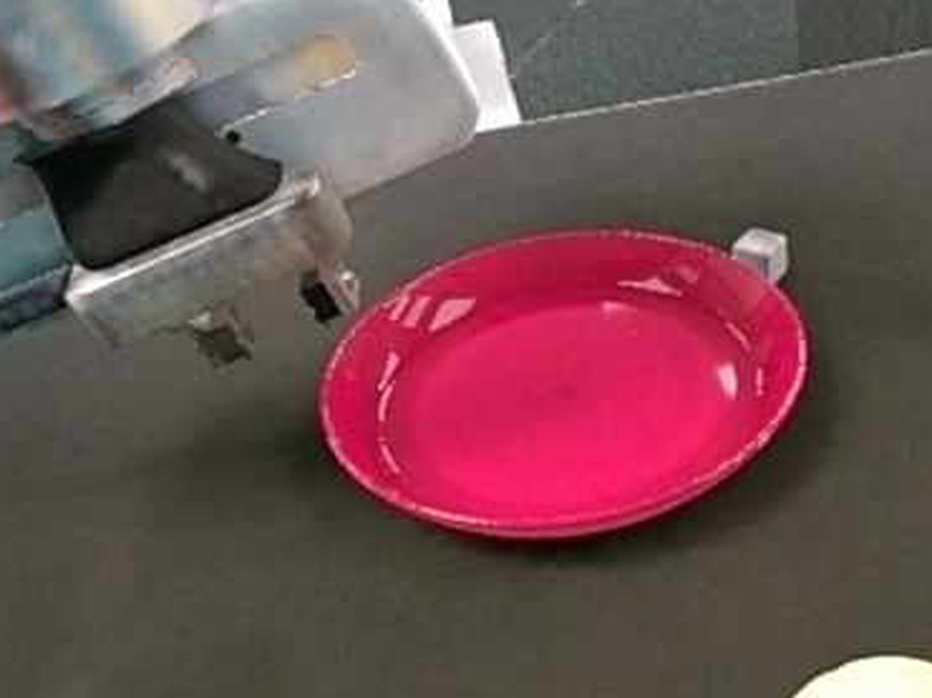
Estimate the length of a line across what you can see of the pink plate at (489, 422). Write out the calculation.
Real size ≈ 18.3 cm
Edges: (324, 384), (801, 384)
Size in the image = 801 - 324 = 477 px
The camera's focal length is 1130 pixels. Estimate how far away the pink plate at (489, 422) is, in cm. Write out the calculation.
Depth = focal length × real size / size in the image = 1130 × 18.3 / 477 = 43.4 cm
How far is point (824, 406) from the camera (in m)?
0.428
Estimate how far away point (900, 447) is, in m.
0.405
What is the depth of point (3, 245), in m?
0.362
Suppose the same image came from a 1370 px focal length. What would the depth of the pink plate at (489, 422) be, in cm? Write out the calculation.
Depth = focal length × real size / size in the image = 1370 × 18.3 / 477 = 52.6 cm
